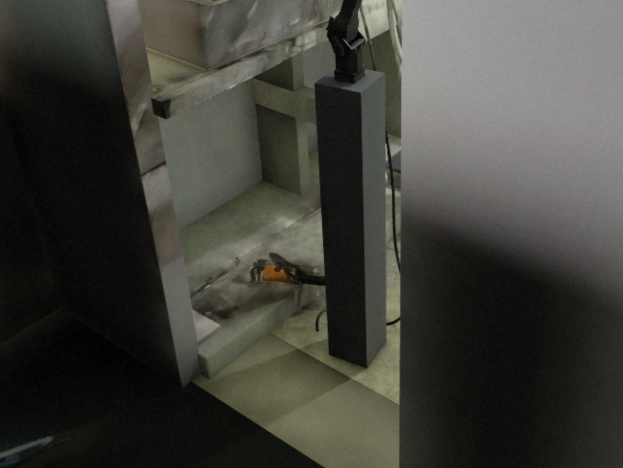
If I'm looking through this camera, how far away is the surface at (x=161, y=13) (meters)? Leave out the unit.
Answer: 2.24
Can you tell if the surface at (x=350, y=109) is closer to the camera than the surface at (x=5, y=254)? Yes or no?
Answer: Yes
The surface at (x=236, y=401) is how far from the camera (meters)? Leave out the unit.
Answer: 2.57
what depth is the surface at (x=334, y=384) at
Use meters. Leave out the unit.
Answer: 2.60
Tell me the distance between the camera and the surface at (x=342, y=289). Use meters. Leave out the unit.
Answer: 2.51
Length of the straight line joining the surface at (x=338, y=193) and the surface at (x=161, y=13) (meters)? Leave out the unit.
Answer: 0.69
